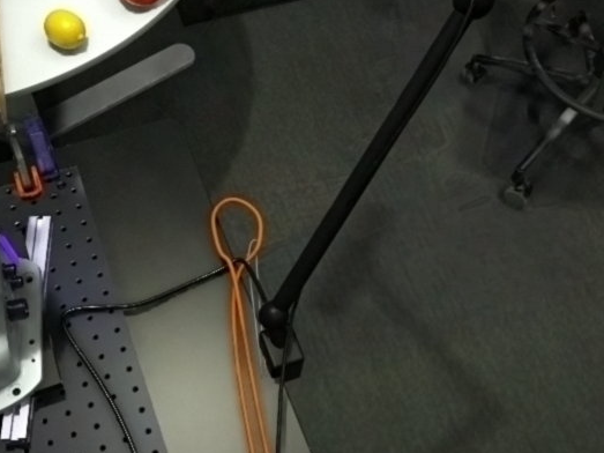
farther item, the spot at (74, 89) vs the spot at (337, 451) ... The spot at (74, 89).
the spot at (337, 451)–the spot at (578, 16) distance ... 4.6 feet.
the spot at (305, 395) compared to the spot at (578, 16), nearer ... The spot at (305, 395).
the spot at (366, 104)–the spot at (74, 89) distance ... 2.6 feet.
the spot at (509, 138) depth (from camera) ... 6.8 feet.
